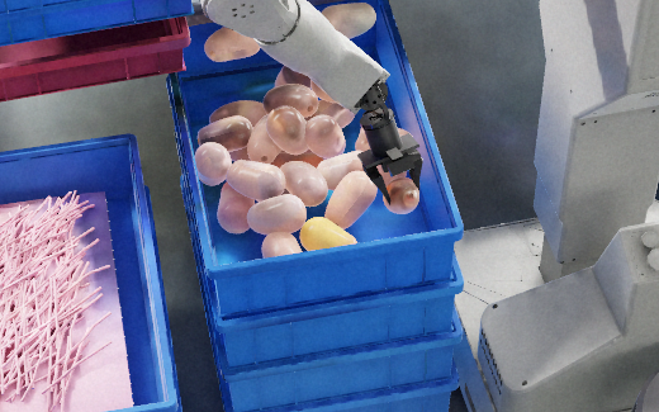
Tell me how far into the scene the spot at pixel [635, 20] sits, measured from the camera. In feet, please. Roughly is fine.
Approximately 8 ft
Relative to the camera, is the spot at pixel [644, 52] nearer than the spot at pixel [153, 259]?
Yes
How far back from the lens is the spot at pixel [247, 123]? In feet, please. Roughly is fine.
Approximately 10 ft
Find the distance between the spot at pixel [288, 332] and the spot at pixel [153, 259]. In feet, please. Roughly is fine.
Approximately 1 ft
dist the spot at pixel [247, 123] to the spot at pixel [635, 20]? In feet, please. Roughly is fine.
Approximately 3 ft
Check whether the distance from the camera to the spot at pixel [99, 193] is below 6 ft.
No
